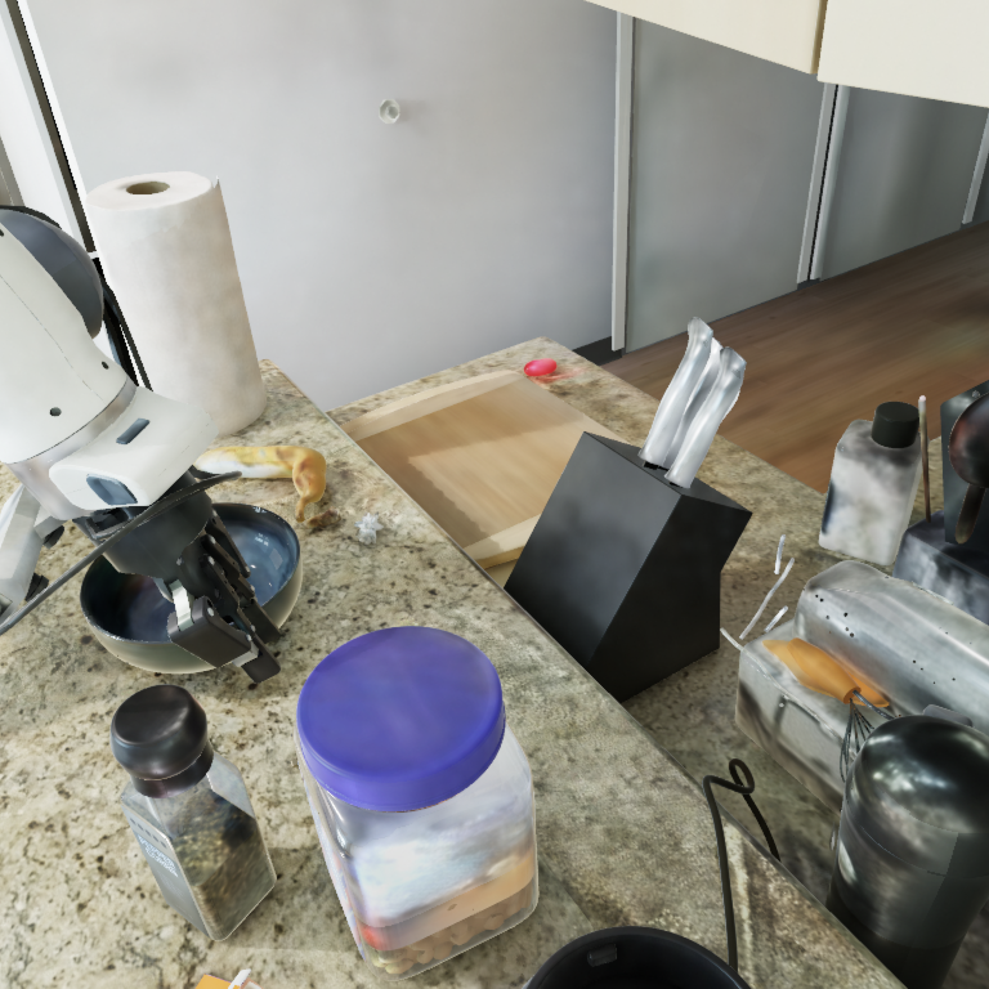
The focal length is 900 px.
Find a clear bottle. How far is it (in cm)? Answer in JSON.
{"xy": [210, 832], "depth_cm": 52.5}
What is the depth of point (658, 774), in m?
0.644
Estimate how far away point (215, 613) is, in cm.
57.0
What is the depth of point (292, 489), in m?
0.984
